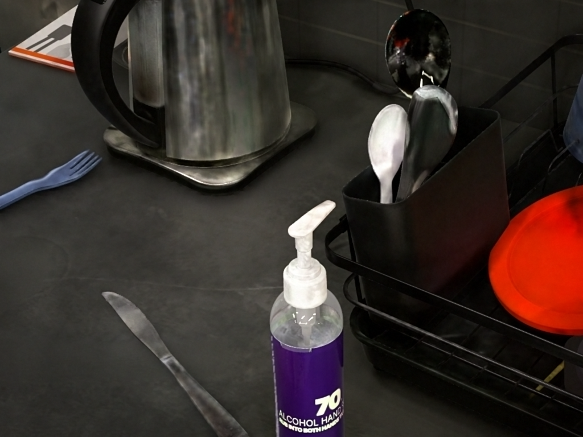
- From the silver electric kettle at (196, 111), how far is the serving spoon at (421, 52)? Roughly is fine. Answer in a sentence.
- The real-world distance between the silver electric kettle at (196, 111) and the serving spoon at (421, 52) is approximately 26 centimeters.
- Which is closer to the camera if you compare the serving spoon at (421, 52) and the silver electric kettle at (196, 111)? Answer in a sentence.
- Checking the serving spoon at (421, 52) against the silver electric kettle at (196, 111), the one with less depth is the serving spoon.
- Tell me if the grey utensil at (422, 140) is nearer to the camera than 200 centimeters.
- yes
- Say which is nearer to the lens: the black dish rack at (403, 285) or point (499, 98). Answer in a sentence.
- Of the black dish rack at (403, 285) and point (499, 98), the shallower in depth is the black dish rack at (403, 285).
